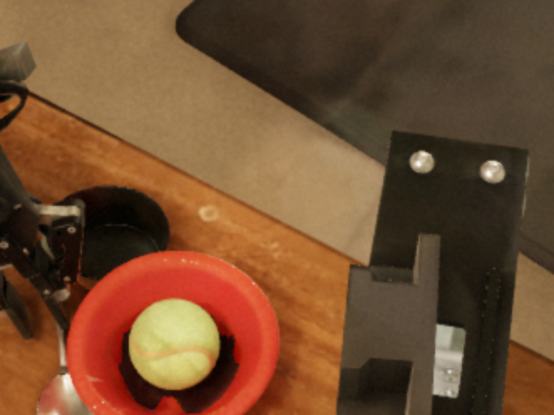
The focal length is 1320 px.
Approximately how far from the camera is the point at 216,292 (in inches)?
38.00

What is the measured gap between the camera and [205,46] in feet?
6.933

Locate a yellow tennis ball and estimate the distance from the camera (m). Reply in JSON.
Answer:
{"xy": [186, 343], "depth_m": 0.912}

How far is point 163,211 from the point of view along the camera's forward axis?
99.5 cm

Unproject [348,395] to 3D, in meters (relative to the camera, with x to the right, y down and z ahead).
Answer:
(0.035, 0.092, 0.651)

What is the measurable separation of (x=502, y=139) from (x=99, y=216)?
42.99 inches

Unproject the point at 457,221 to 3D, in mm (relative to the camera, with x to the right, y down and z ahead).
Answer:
(98, 8, 721)

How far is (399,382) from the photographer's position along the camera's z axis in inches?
25.49

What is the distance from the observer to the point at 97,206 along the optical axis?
3.347 ft

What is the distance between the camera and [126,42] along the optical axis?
212.9 centimetres

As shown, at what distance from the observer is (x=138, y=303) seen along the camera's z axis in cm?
96.9

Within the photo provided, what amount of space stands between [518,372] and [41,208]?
362 millimetres

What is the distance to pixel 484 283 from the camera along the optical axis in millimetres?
701
